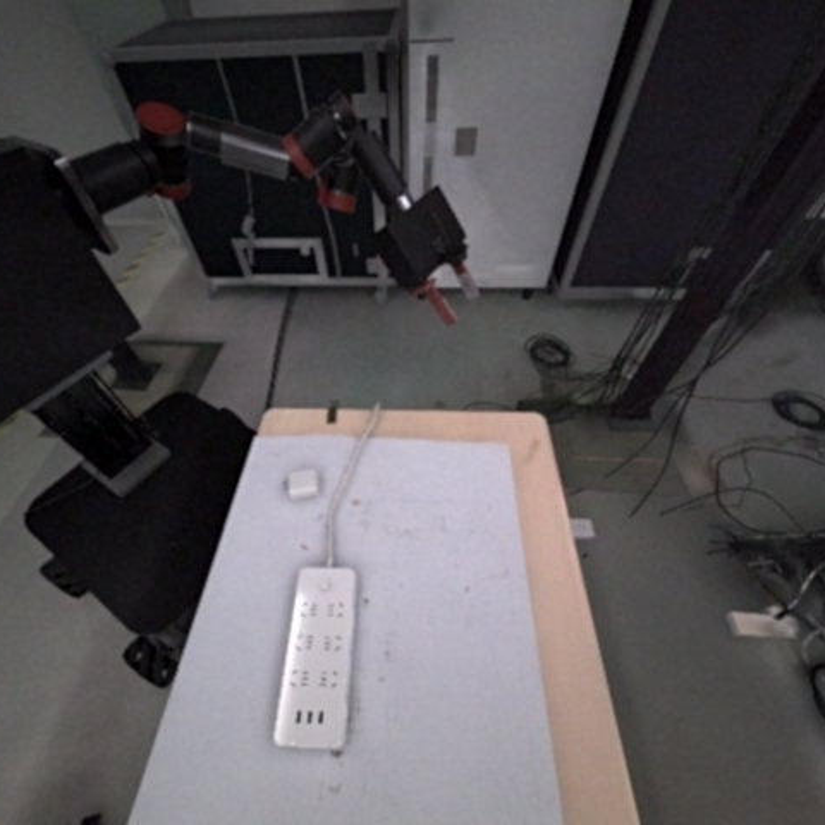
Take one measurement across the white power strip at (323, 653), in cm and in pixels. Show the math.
Actual size ≈ 8.8 cm
Edge pixels: (287, 650), (350, 656)
Size in pixels = √((350 - 287)² + (656 - 650)²) = 63 px
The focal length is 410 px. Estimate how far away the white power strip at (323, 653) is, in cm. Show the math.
Depth = focal length · actual size / size in pixels = 410 · 8.8 / 63 = 57.3 cm
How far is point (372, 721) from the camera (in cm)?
52.9
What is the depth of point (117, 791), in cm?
97.6
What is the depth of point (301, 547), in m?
0.68
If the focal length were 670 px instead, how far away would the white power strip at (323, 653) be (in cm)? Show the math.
Depth = focal length · actual size / size in pixels = 670 · 8.8 / 63 = 93.6 cm
